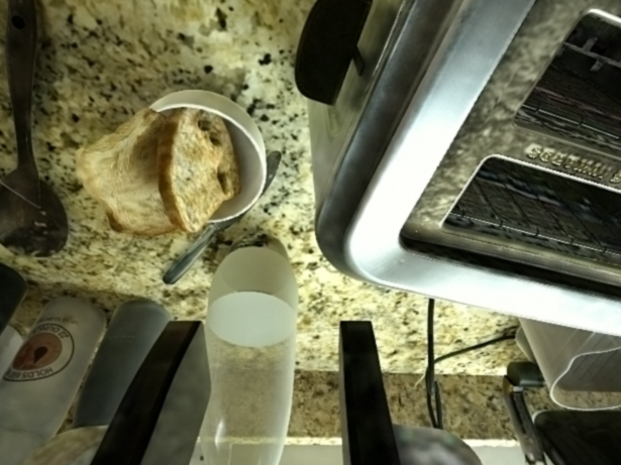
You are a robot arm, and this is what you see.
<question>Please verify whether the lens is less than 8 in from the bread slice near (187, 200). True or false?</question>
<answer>False</answer>
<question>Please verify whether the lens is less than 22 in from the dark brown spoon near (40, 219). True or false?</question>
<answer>True</answer>
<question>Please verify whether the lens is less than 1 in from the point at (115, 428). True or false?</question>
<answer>False</answer>
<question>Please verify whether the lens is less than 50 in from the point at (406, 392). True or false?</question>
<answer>True</answer>
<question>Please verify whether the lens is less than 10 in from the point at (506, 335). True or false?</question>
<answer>False</answer>
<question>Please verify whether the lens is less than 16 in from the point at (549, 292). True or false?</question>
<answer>True</answer>
